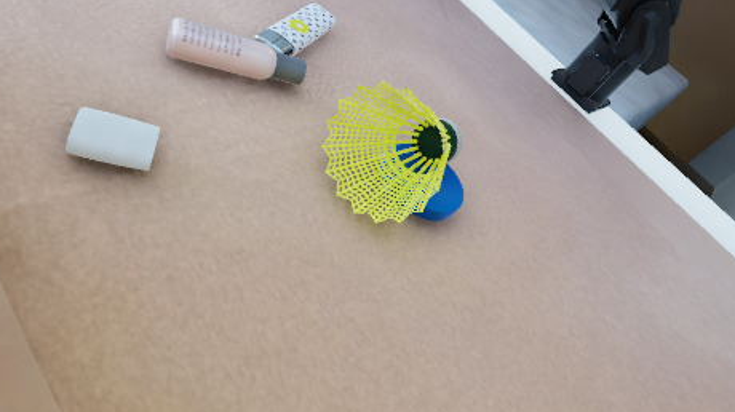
Check which of the white patterned cylinder near column 282, row 32 and the small pink bottle near column 221, row 43 is farther from the camera.
(A) the white patterned cylinder
(B) the small pink bottle
A
Camera-to-yellow shuttlecock near column 437, row 146 range?
(A) 118 cm
(B) 57 cm
(C) 27 cm
C
From the camera, how far is point column 194, row 178?
(A) 201 cm
(B) 46 cm
(C) 22 cm
(D) 96 cm
C
How far away from the viewer does point column 130, row 288 sit?
(A) 36 cm
(B) 17 cm
B
Tell me the distance between the camera and point column 74, row 371.
(A) 15 cm
(B) 23 cm
(C) 10 cm
(D) 7 cm
A
Give me the range from the camera to the white plastic cap near column 87, row 128.
(A) 9 cm
(B) 13 cm
(C) 28 cm
(D) 19 cm
D
Determine the additional camera distance of point column 494, row 267 over point column 208, row 377.
(A) 23 cm
(B) 16 cm
(C) 11 cm
(D) 33 cm
C
